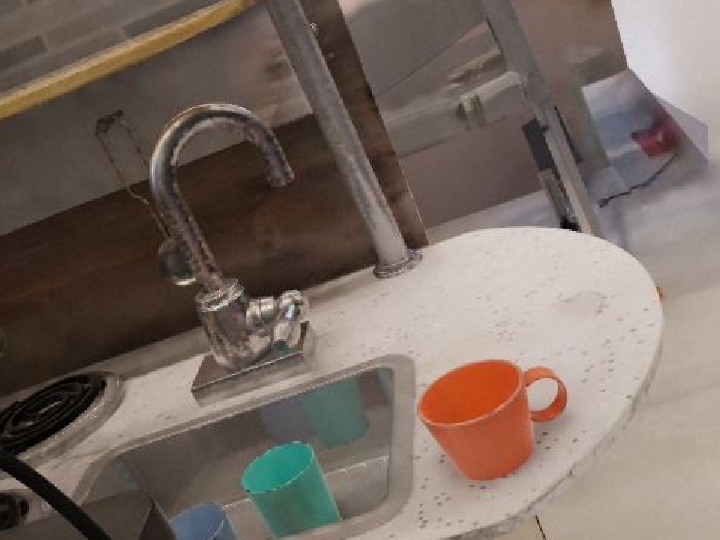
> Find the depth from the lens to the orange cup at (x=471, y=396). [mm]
482 mm
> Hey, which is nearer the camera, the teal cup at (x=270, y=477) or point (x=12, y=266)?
the teal cup at (x=270, y=477)
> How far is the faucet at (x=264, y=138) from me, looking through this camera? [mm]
648 mm
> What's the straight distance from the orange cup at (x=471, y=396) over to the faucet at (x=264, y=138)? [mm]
265 mm
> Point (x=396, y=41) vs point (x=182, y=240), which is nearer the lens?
point (x=182, y=240)
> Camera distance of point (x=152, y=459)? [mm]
652 mm
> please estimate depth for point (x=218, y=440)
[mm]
641 mm
